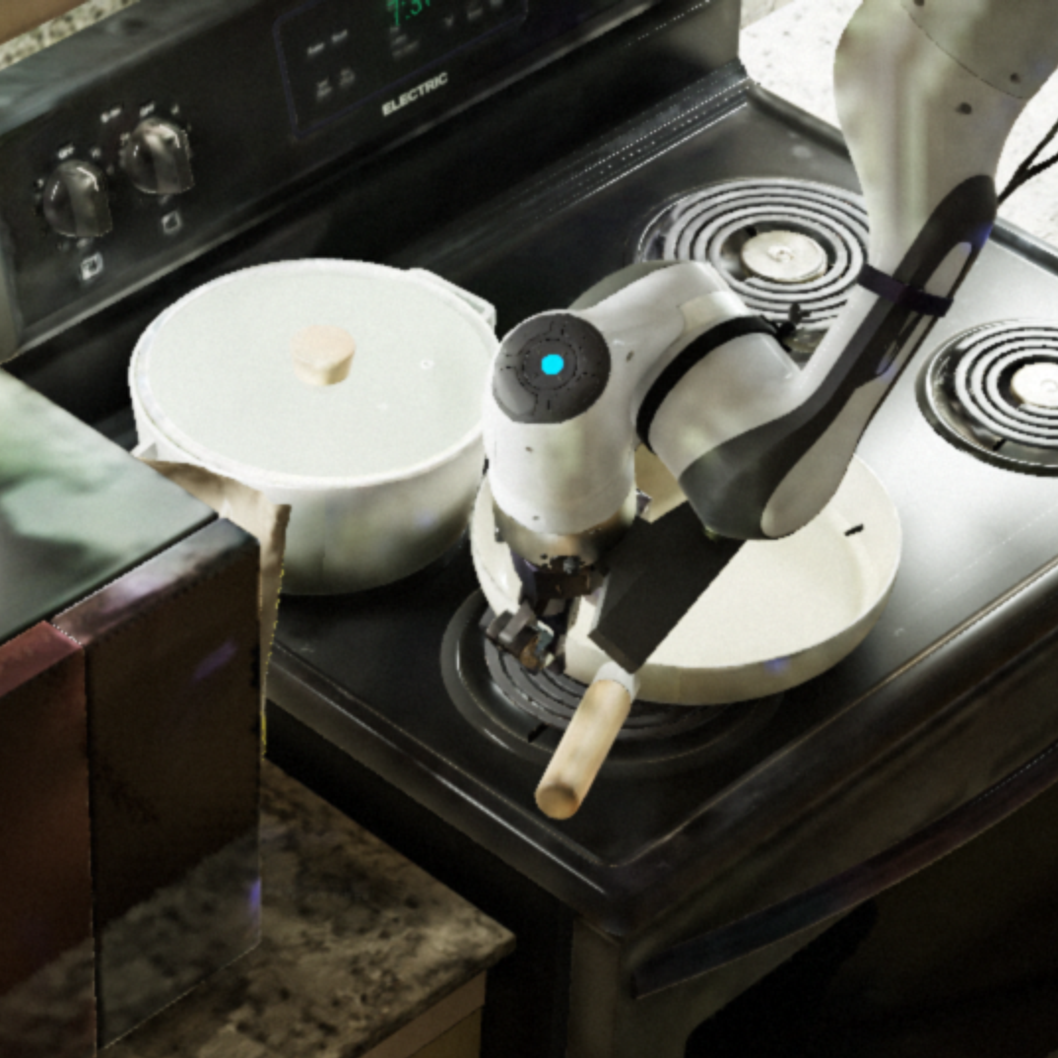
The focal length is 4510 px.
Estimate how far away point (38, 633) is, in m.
2.558
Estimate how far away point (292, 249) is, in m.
3.205
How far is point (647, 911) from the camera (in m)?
2.830
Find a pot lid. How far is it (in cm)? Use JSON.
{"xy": [314, 402], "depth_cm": 299.0}
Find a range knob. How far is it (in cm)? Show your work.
Position in the image: (164, 152)
Opposite edges: (153, 118), (161, 194)
Size in the image = sqrt((161 - 153)^2 + (194 - 118)^2) = 76 px
Actual size: about 5.2 cm
Distance = focal length * actual size / size in the image = 4510 * 5.2 / 76 = 308.6 cm
